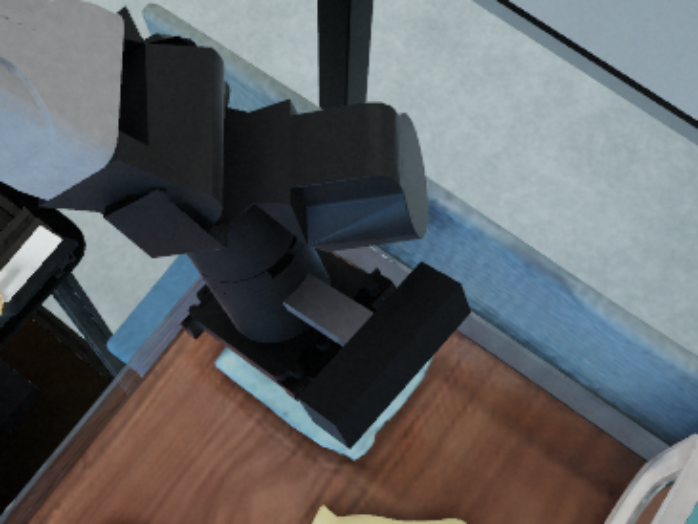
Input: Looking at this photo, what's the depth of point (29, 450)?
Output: 116.6 centimetres
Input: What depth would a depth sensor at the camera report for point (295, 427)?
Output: 65.1 centimetres
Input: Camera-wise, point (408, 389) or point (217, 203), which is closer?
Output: point (217, 203)
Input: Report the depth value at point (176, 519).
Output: 63.8 centimetres
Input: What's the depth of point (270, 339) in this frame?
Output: 54.1 centimetres
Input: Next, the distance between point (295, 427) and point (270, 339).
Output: 12.8 centimetres
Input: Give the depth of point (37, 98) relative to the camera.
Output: 36.2 centimetres
